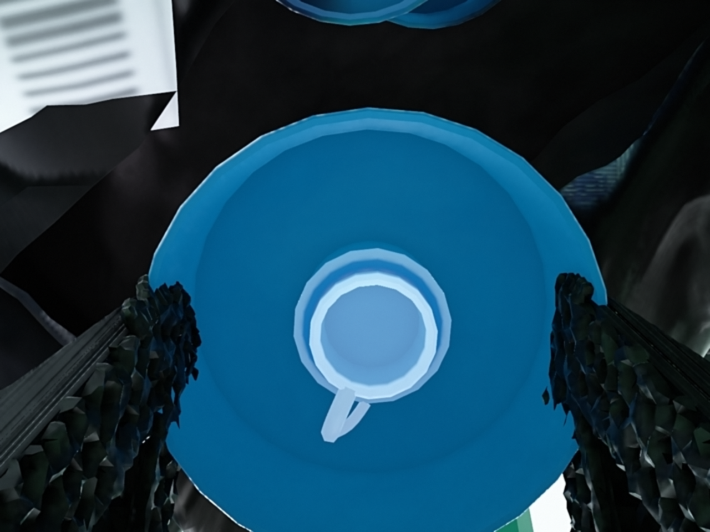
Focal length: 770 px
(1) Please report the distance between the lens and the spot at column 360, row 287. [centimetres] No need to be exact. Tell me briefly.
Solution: Maybe 11 centimetres.
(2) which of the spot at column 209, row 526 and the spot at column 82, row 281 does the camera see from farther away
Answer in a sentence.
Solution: The spot at column 82, row 281 is more distant.
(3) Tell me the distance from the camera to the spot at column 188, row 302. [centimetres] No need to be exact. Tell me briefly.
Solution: Somewhere near 10 centimetres.
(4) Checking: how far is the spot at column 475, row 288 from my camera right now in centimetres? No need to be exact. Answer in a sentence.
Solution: It's 12 centimetres away.
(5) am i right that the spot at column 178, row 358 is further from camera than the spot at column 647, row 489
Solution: yes
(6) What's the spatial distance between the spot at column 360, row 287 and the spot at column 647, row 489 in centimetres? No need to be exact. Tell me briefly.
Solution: Estimated: 5 centimetres.
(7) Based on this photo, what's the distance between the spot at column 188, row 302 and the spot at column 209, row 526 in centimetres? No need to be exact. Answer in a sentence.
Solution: The distance is about 11 centimetres.
